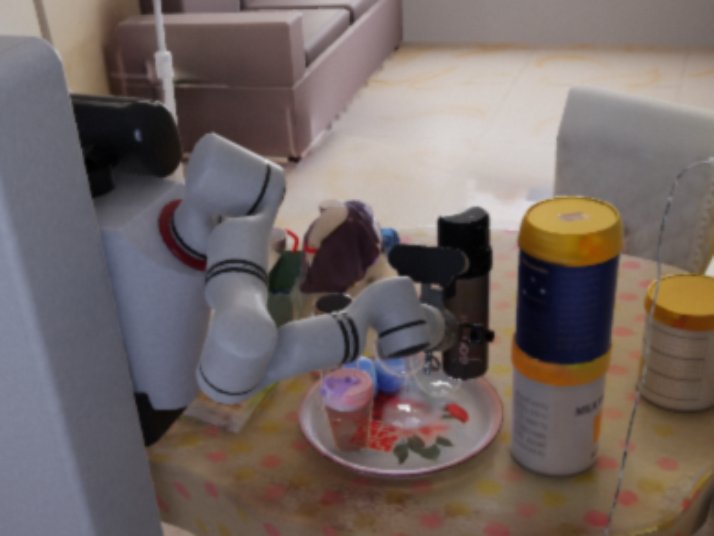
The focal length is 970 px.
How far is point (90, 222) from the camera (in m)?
1.136
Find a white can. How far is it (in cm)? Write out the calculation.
Pixel: (540, 438)
Opposite edges: (511, 420), (600, 427)
Size in the image = sqrt((600 - 511)^2 + (427 - 420)^2) = 89 px
Real size ≈ 12.1 cm
Distance = focal length * real size / size in the image = 970 * 12.1 / 89 = 131.9 cm
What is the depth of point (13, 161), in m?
1.001
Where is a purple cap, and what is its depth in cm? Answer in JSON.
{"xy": [341, 255], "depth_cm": 170.9}
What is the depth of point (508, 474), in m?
1.423
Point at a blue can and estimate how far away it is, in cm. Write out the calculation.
Pixel: (566, 319)
Opposite edges: (516, 305), (613, 309)
Size in the image = sqrt((613 - 516)^2 + (309 - 305)^2) = 97 px
Real size ≈ 12.1 cm
Distance = focal length * real size / size in the image = 970 * 12.1 / 97 = 121.0 cm
